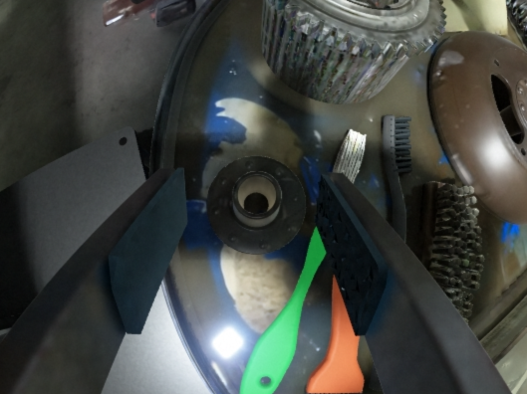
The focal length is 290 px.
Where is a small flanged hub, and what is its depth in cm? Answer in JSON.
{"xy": [272, 178], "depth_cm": 12.6}
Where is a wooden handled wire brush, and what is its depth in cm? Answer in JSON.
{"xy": [435, 252], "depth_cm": 14.4}
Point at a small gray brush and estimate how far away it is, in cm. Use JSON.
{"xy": [391, 150], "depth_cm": 16.0}
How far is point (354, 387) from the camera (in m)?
0.147
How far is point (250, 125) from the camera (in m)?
0.167
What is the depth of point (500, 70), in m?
0.133
